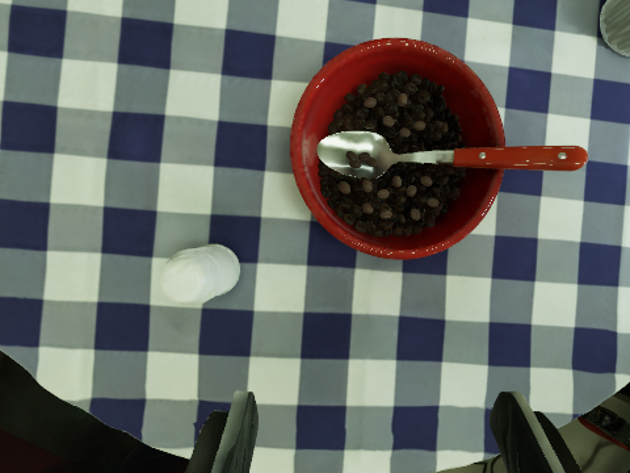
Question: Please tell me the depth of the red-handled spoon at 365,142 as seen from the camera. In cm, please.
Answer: 27cm.

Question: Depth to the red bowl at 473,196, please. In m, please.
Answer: 0.24m.

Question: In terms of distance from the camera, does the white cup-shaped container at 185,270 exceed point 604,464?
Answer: No.

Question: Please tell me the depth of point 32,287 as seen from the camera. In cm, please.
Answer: 28cm.

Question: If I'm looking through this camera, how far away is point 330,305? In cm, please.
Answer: 28cm.

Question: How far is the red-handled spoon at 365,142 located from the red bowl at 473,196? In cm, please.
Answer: 10cm.

